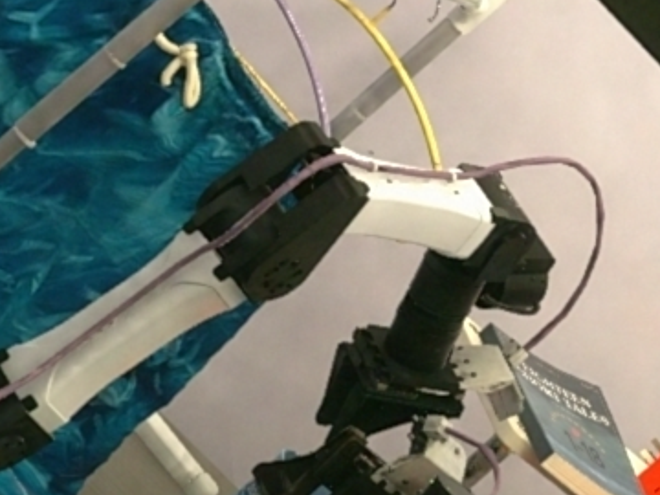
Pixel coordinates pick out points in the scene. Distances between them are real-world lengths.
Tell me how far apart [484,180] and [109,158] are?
13.80 inches

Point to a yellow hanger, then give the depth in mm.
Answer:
(382, 44), 3590 mm

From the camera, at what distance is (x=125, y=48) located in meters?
3.258

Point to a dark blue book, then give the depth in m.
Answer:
(583, 459), 3.547 m

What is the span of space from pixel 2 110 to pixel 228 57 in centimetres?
20.7

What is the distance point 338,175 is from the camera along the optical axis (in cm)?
309.6

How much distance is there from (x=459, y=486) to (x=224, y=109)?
0.405m

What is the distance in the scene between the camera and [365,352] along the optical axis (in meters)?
3.349

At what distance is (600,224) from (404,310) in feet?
0.617

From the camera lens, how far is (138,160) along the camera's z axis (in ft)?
11.127

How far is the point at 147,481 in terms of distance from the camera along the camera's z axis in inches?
148.26

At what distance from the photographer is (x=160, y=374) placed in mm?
3430

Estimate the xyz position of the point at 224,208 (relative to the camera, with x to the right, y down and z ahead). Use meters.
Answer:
(-0.086, -0.032, 3.119)

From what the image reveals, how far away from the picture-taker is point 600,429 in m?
3.644

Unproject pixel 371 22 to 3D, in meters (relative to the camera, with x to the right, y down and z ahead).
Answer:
(0.039, -0.210, 3.593)

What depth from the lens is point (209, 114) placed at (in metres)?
3.379
